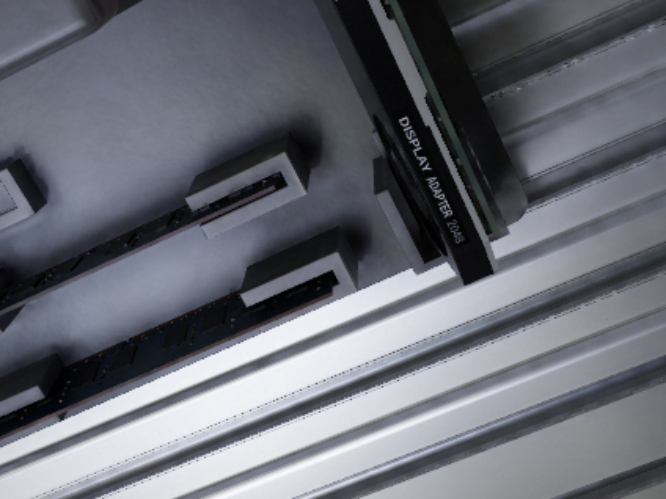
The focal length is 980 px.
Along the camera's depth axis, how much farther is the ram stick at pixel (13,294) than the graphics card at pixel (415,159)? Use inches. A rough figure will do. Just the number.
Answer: 3
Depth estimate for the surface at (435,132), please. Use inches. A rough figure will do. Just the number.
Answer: 9
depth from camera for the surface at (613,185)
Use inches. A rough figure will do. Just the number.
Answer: 13
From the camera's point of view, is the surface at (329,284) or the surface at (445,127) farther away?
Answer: surface at (329,284)
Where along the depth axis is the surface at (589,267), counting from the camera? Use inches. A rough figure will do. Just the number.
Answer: 13
